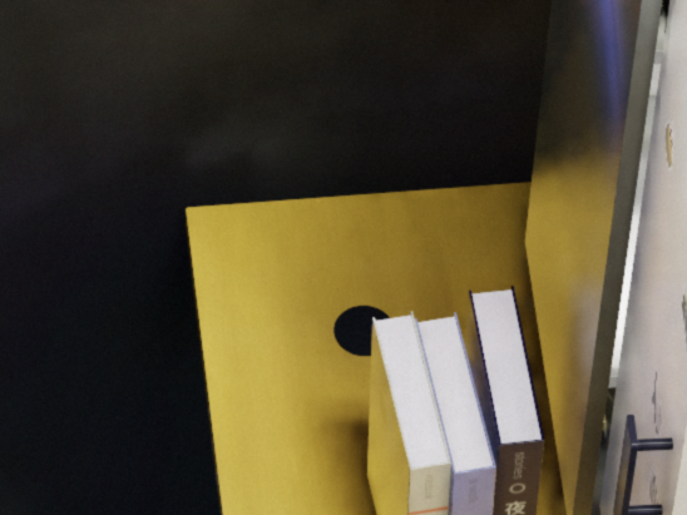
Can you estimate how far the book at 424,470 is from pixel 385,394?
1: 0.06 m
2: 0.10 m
2
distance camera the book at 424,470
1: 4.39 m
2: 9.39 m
1
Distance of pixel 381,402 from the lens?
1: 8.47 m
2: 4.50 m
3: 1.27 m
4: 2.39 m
2
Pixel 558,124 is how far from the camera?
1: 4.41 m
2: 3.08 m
1
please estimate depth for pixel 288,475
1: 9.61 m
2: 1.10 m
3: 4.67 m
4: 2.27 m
3
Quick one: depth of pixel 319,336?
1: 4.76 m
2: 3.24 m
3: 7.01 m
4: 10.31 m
1
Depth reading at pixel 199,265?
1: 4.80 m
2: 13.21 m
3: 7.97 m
1
